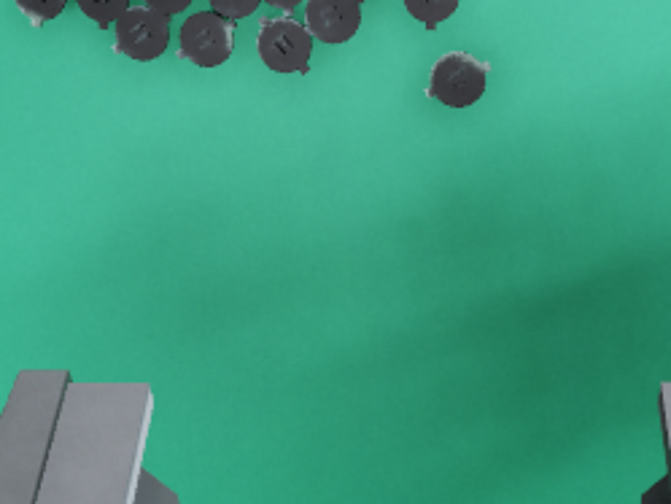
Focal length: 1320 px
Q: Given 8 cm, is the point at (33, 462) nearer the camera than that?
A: nope
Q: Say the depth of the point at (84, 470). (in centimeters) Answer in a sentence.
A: The z-distance from the camera to the point at (84, 470) is 12 cm.
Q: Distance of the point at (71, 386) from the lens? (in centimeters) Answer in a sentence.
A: The point at (71, 386) lies at roughly 13 cm from the camera.
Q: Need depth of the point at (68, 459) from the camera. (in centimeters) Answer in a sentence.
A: The estimated depth of the point at (68, 459) from the camera is 12 cm.
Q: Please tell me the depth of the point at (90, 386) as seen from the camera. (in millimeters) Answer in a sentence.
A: The range from the camera to the point at (90, 386) is 126 mm.
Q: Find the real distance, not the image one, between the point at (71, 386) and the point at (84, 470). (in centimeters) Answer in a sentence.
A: The point at (71, 386) and the point at (84, 470) sit about 1 cm from each other.
